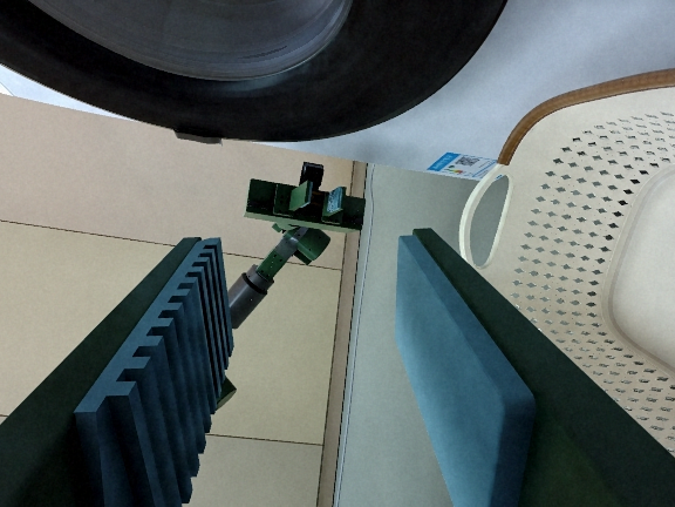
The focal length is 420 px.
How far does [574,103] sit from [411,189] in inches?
30.56

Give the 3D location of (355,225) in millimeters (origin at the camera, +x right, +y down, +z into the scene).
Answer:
(23, -36, 559)

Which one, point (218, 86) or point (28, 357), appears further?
point (28, 357)

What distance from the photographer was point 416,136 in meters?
0.532

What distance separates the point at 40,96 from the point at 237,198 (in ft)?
3.221

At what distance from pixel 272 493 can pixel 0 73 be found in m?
1.342

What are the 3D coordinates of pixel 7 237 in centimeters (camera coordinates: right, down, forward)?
(-108.6, -5.2, 131.6)

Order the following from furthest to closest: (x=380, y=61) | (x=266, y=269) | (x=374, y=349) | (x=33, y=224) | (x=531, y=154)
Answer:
(x=33, y=224) → (x=374, y=349) → (x=266, y=269) → (x=531, y=154) → (x=380, y=61)

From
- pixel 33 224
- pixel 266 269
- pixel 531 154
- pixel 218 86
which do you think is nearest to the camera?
pixel 531 154

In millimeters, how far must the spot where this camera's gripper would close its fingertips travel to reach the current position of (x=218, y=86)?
426

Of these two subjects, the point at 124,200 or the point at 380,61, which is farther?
the point at 124,200

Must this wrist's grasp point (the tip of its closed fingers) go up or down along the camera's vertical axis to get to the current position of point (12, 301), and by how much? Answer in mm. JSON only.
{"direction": "down", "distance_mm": 145}

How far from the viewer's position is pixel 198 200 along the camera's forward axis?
1.472m

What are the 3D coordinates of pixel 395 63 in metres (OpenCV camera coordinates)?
(0.047, -0.158, 0.354)

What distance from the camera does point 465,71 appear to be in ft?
1.301

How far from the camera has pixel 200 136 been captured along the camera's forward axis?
503mm

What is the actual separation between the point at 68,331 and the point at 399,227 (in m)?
1.096

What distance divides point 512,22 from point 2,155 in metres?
1.637

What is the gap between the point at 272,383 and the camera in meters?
1.418

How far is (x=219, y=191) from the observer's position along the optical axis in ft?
4.900

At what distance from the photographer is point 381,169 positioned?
56.87 inches

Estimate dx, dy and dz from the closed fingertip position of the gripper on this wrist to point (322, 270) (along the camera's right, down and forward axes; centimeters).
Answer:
(-5.1, 5.4, 144.1)

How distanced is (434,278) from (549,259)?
17.36 inches

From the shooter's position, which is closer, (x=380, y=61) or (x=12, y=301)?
(x=380, y=61)

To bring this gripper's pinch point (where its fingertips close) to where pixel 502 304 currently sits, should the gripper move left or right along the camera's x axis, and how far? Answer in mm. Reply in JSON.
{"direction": "right", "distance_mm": 26}

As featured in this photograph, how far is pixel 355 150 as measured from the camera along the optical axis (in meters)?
0.588

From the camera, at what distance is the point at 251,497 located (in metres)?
1.343
